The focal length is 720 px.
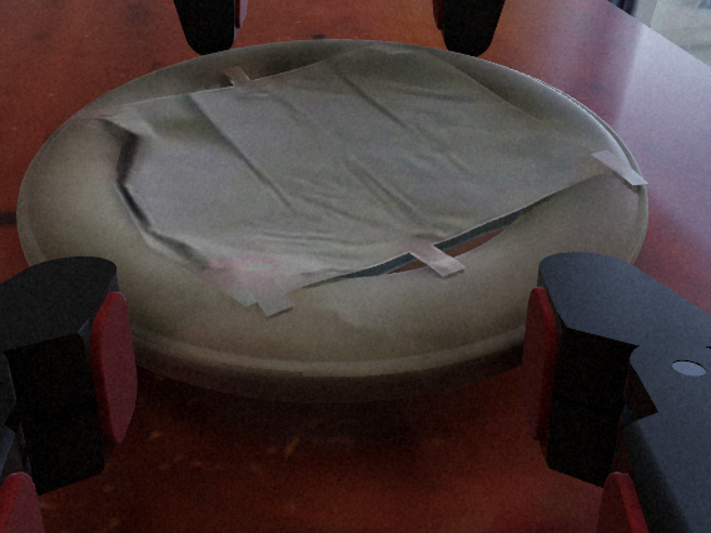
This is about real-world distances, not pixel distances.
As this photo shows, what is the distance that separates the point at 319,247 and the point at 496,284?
0.06 meters

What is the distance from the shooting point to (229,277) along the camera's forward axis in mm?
219

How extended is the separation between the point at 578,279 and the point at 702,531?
0.09 metres

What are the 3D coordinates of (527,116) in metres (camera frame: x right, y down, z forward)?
(0.072, -0.063, 0.305)

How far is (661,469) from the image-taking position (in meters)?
0.11

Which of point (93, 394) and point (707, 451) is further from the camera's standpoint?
point (93, 394)

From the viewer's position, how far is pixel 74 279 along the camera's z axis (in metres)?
0.18

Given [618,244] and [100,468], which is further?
[618,244]

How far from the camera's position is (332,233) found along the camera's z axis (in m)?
0.24

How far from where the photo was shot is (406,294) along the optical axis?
214 mm

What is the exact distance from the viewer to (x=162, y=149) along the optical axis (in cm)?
28.7

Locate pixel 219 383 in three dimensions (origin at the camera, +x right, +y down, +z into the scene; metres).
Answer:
(-0.038, 0.033, 0.203)

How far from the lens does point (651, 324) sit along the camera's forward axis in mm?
158

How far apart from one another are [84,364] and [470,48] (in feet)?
0.92

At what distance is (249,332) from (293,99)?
15.2cm

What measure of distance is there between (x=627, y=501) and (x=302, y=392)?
10.6 centimetres

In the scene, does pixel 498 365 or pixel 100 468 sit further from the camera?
pixel 498 365

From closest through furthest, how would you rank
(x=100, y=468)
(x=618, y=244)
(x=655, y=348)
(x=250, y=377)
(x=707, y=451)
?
1. (x=707, y=451)
2. (x=655, y=348)
3. (x=100, y=468)
4. (x=250, y=377)
5. (x=618, y=244)

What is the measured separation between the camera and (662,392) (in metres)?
0.13

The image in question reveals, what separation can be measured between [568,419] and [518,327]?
49 mm

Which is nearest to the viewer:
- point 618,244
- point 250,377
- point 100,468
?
point 100,468

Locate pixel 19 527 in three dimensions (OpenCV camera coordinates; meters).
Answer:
(-0.052, 0.040, 0.111)

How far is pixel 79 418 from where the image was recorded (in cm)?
16.2
